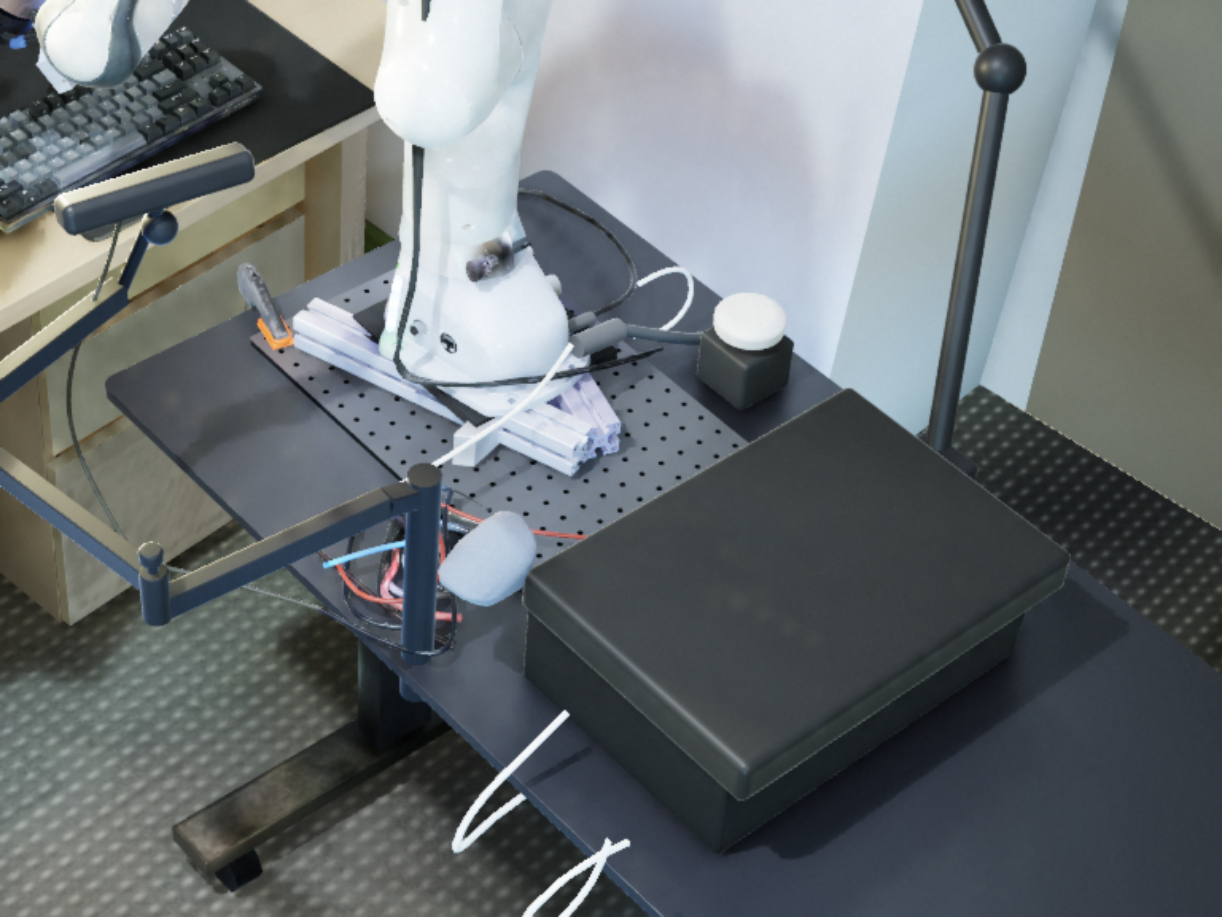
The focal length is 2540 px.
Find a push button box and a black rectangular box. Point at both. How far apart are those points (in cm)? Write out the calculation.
Push button box: pixel (750, 320), depth ≈ 254.2 cm
Black rectangular box: pixel (778, 588), depth ≈ 221.8 cm
Gap in the image plane ≈ 25.1 cm
Depth gap = 254.2 − 221.8 = 32.4 cm
Total distance = √(gap in the image plane² + depth gap²) = √(25.1² + 32.4²) = 41.0 cm
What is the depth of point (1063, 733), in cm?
230.4
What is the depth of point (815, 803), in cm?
222.5
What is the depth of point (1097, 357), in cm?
356.3
